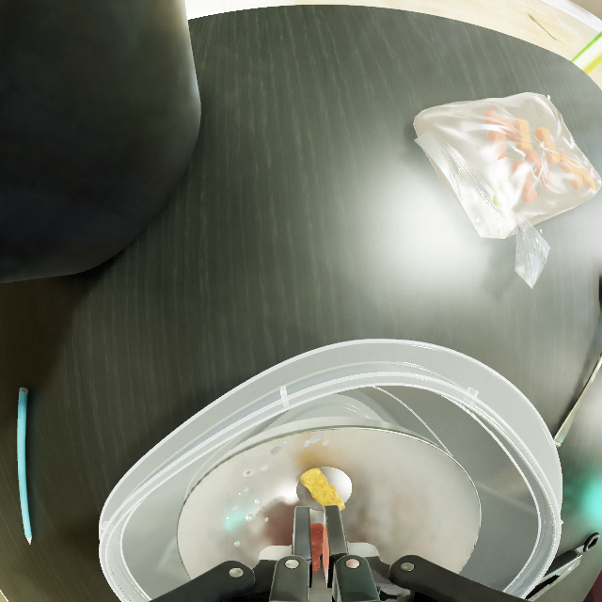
1. If the gripper were to line up with the blue pencil, would it shift left or right?
left
2. How far am I from the yellow gummy candy seen at (x=329, y=496), measured at the fingertips?
1.7 centimetres
3. What's the along-axis gap between the gripper tips and the blue pencil?
2.2 centimetres
